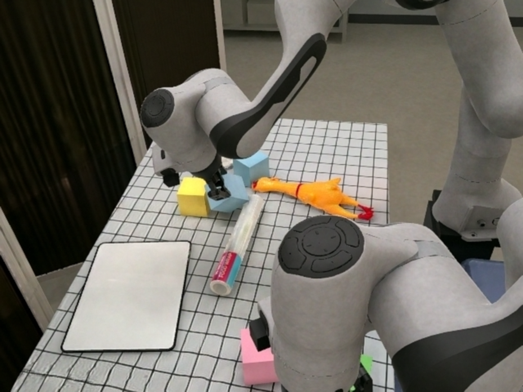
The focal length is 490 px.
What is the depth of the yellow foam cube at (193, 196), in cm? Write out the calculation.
Real size ≈ 9.9 cm
Edges: (193, 178), (193, 216)
Size in the image = 216 - 178 = 38 px
Depth = focal length · real size / size in the image = 490 · 9.9 / 38 = 127.7 cm
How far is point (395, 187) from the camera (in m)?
2.479
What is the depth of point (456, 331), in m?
0.358
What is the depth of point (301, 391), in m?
0.466
